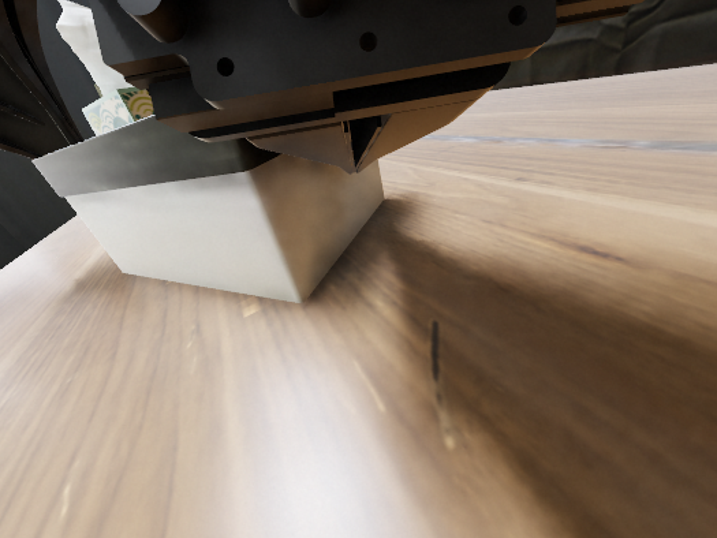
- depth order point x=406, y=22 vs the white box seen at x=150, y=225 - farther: the white box seen at x=150, y=225
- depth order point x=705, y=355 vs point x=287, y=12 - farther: point x=705, y=355
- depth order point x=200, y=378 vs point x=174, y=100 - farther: point x=200, y=378
